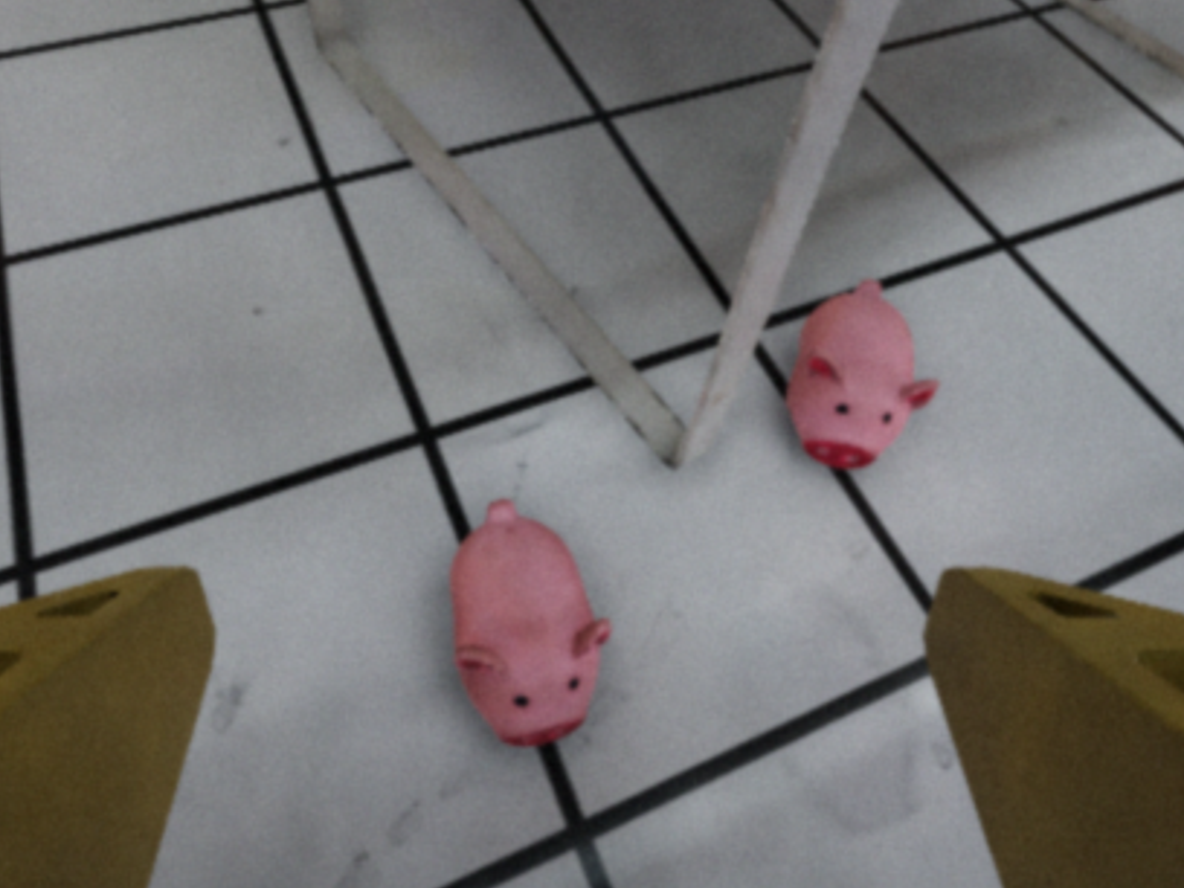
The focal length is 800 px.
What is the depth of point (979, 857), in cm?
16.7
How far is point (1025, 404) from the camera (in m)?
0.229
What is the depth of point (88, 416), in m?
0.211
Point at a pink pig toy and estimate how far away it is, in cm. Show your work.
Pixel: (509, 666)
Edges: (469, 534), (577, 728)
Size in pixels = √((577 - 469)² + (728 - 534)²) = 222 px
True size ≈ 4.6 cm
Depth = focal length · true size / size in pixels = 800 · 4.6 / 222 = 16.6 cm
